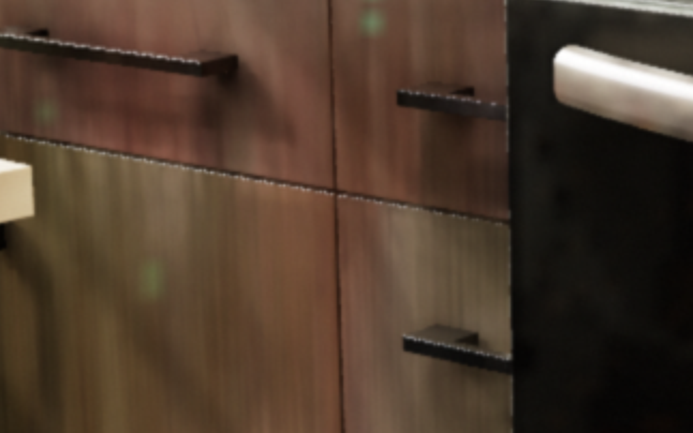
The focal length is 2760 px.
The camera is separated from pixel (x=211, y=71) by 1.80 meters.
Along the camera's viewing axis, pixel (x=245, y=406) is 1.88 meters out.
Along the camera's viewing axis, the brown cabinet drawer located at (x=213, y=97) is 1.84 meters out.
